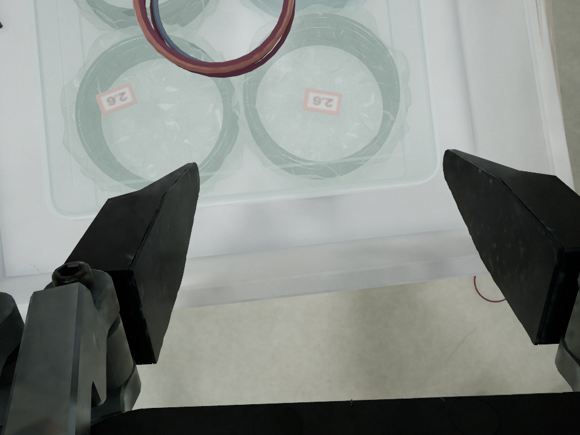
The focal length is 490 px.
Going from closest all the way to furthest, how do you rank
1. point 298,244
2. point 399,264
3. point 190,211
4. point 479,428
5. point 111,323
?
point 479,428
point 111,323
point 190,211
point 399,264
point 298,244

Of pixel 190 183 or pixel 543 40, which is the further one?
pixel 543 40

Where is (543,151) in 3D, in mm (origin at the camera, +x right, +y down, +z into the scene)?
(89, -23, 173)

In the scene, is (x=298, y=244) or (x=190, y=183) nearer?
(x=190, y=183)

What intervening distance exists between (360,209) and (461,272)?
0.06 metres

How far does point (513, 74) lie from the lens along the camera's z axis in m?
0.18

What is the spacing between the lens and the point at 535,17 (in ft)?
0.57

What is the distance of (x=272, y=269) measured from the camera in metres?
0.18

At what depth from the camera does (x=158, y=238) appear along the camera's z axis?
0.09 m

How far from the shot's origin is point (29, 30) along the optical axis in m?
0.22

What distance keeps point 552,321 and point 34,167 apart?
20.7 centimetres

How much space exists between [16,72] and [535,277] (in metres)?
0.22

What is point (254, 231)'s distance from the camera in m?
0.21

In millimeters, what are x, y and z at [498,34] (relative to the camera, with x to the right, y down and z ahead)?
(80, -70, 189)

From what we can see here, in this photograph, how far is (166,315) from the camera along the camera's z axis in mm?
95

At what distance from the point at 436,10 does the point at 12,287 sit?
0.689 feet

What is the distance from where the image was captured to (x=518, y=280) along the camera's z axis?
92mm
